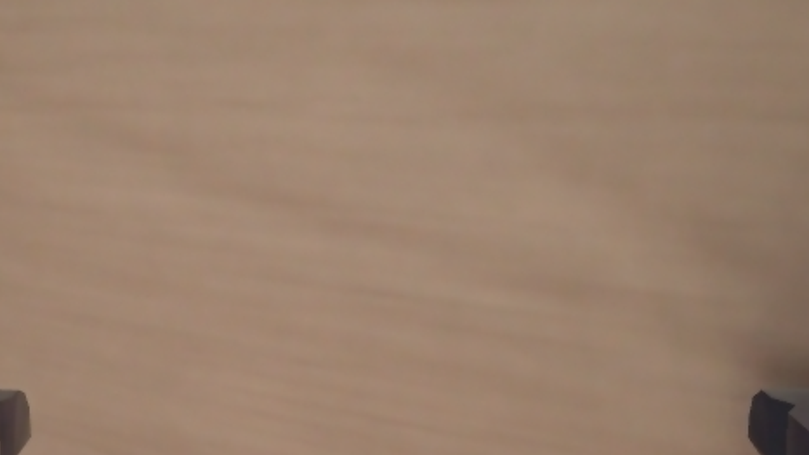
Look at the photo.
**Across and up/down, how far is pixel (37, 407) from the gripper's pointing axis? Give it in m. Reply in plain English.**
Aligning the claw with pixel (37, 407) in the gripper frame takes 0.061 m left and 0.021 m down.

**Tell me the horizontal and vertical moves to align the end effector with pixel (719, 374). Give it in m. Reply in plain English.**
I'd say 0.038 m right and 0.007 m up.

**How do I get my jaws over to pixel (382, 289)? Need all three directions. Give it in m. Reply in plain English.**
You'd move 0.000 m left, 0.012 m up and 0.028 m forward.

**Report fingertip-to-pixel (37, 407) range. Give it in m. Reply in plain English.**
My estimate: 0.102 m.

